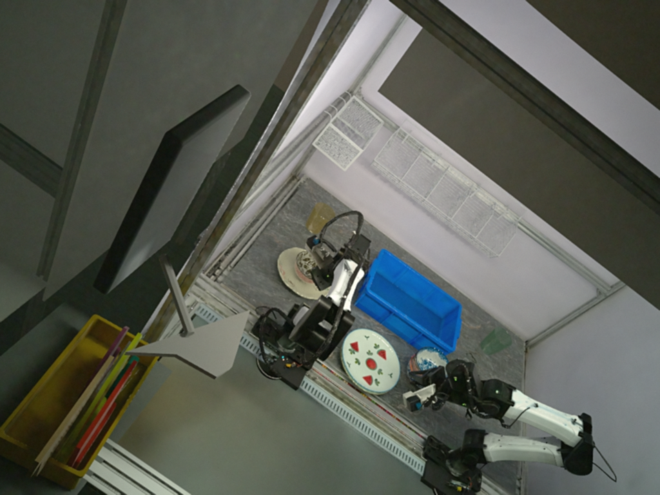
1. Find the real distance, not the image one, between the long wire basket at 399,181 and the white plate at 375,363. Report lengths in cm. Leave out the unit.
62
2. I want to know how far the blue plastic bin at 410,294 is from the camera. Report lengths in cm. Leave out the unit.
189
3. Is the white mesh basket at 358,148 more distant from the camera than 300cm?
nope
